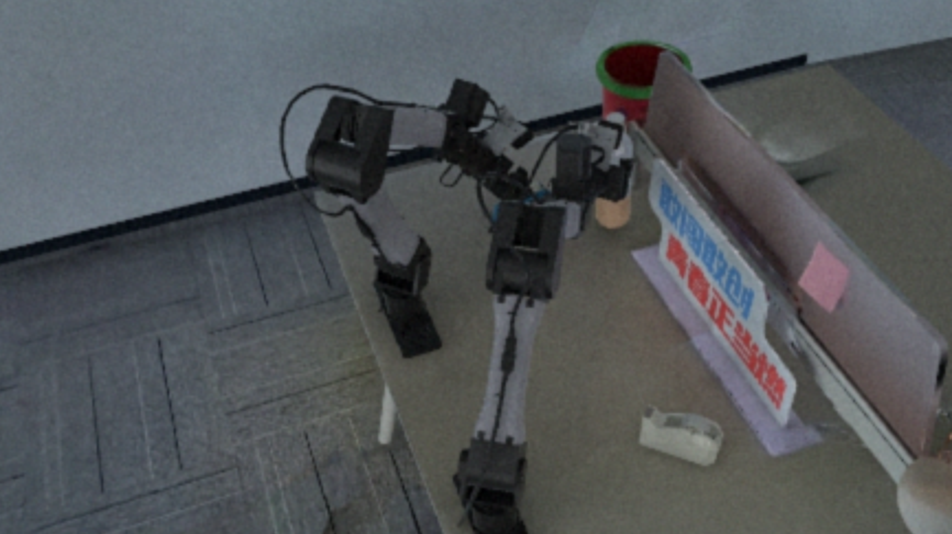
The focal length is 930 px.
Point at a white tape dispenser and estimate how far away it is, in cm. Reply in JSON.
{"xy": [669, 425], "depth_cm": 142.7}
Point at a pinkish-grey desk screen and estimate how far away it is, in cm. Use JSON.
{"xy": [757, 196], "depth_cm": 142.6}
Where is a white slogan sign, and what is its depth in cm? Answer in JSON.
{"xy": [715, 319], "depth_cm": 154.9}
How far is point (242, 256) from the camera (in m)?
2.876
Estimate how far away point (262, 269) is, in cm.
283.4
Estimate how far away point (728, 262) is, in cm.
144.2
